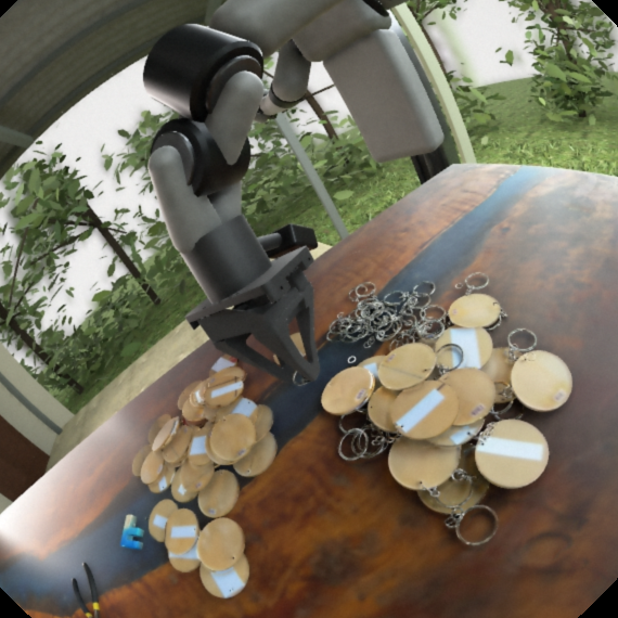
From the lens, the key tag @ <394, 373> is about 22.6 cm away.
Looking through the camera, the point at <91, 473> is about 33.0 cm away.
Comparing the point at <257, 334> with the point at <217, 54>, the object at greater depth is the point at <257, 334>.
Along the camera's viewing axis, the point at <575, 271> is 19.6 cm out.
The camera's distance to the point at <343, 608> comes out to 10.8 cm.
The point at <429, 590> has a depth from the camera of 9.8 cm.
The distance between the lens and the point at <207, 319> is 20.9 cm.
